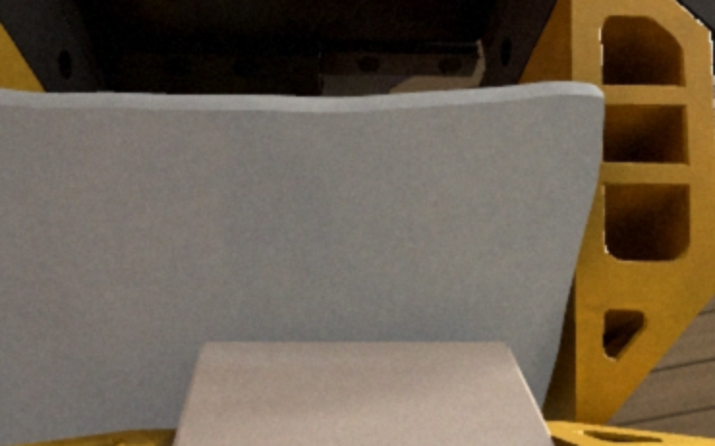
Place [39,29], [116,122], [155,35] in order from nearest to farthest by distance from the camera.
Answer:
[116,122], [39,29], [155,35]

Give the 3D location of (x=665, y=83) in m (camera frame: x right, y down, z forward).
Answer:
(0.044, -0.020, 0.083)

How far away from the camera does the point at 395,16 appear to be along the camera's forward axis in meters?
0.117

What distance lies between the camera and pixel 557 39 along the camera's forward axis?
0.273ft

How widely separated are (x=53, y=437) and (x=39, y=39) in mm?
66

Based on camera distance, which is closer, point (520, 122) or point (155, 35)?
point (520, 122)

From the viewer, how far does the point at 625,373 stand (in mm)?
75

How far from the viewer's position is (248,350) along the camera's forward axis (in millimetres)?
65

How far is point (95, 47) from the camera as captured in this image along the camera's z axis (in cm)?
11.9

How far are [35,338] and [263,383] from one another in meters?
0.030

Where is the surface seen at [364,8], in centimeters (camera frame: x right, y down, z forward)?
(0.1, -4.5, 11.5)

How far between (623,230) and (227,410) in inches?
2.57

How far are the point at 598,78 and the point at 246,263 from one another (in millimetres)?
53

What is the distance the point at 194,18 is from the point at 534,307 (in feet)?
0.291

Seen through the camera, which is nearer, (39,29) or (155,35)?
(39,29)

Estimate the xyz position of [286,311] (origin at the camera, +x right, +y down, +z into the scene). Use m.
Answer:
(-0.008, 0.010, 0.064)

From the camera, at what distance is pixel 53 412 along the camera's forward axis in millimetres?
74

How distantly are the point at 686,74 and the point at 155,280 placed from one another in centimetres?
7.4

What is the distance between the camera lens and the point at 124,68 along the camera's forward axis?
0.123 meters

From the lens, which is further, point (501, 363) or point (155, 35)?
point (155, 35)

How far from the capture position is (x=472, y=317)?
71 mm

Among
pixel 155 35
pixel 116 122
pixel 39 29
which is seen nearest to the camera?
pixel 116 122

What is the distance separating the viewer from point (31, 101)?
54mm
